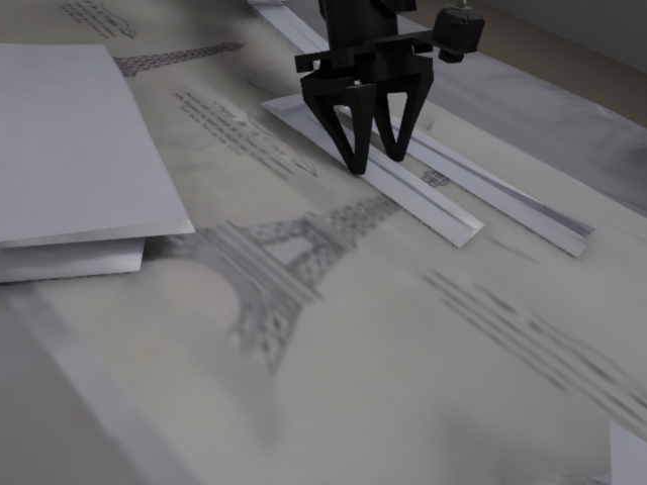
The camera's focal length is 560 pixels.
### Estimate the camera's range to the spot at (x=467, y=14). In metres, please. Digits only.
0.387

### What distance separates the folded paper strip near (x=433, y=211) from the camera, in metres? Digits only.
0.451

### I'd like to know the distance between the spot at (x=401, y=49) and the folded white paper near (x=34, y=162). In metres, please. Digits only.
0.278

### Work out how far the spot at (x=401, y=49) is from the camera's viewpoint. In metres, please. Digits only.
0.442

